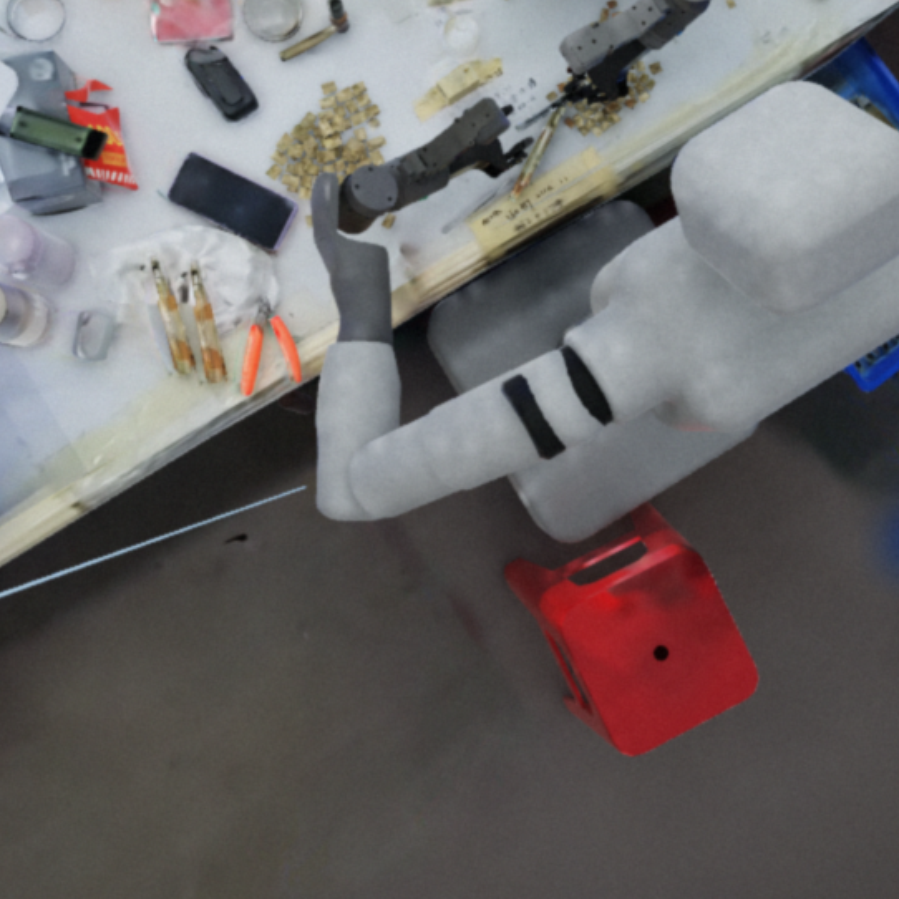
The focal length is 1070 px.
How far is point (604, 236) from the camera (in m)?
2.024
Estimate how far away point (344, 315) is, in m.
1.200
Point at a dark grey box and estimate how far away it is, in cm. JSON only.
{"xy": [43, 155], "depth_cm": 137.5}
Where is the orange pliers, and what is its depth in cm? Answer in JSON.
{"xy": [251, 352], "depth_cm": 144.4}
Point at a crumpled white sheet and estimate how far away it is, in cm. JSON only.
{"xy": [242, 282], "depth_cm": 144.7}
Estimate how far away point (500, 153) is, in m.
1.347
